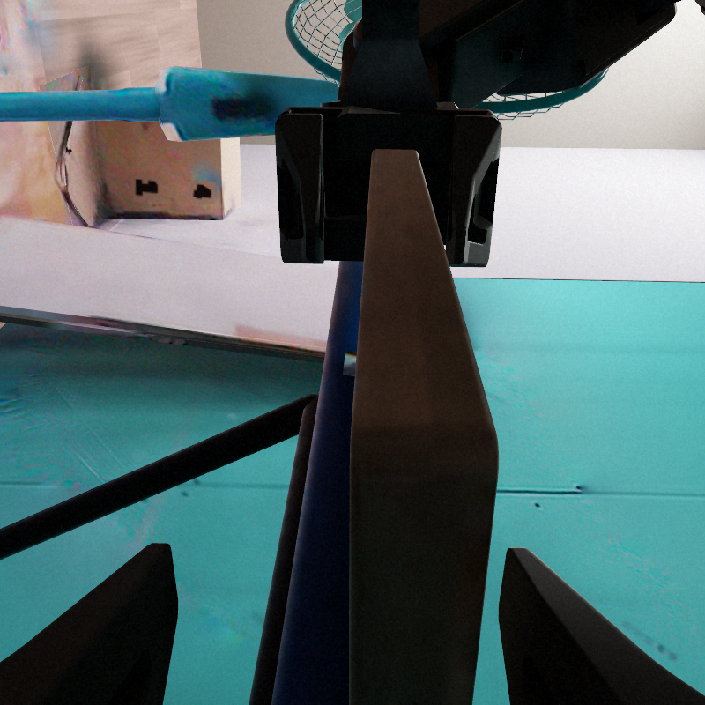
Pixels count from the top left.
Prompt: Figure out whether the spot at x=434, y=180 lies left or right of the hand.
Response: right

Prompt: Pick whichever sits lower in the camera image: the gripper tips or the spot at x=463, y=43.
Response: the gripper tips

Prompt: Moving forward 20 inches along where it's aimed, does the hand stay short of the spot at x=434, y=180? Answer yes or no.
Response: no

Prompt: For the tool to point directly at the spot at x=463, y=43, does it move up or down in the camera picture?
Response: up

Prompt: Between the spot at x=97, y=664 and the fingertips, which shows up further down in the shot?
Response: the spot at x=97, y=664

